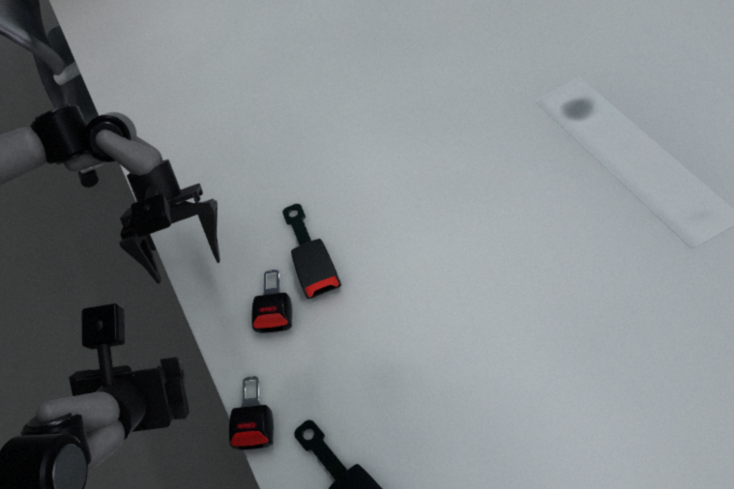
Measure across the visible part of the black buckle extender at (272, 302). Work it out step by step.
Actual size ≈ 8.8 cm
Opposite edges: (272, 269), (272, 332)
Apparent size = 332 - 269 = 63 px
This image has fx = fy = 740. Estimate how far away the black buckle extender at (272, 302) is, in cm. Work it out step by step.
Distance from the camera = focal length × actual size / apparent size = 740 × 8.8 / 63 = 103.4 cm
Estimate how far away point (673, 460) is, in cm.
75.9
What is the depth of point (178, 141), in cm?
121.1
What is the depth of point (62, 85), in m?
1.608
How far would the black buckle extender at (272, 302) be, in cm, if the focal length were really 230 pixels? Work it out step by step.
Distance from the camera = focal length × actual size / apparent size = 230 × 8.8 / 63 = 32.1 cm
